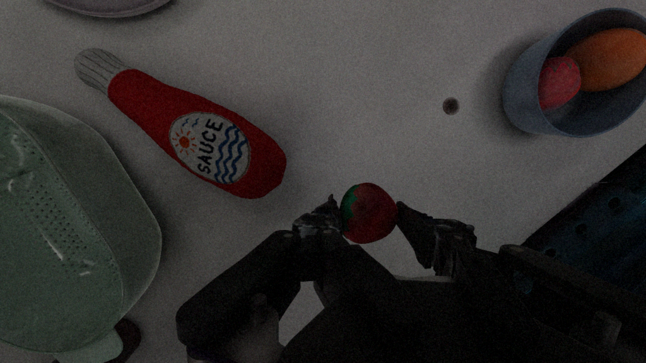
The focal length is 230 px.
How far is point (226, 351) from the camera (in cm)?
5.9
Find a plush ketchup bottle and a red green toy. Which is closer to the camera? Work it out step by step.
Plush ketchup bottle: pixel (200, 139), depth ≈ 21.1 cm
Red green toy: pixel (365, 224), depth ≈ 15.8 cm
Comparison: 15.8 < 21.1
Answer: red green toy
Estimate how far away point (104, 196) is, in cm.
22.6
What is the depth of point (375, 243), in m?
0.32
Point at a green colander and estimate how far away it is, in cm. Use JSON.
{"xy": [43, 299], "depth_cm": 27.5}
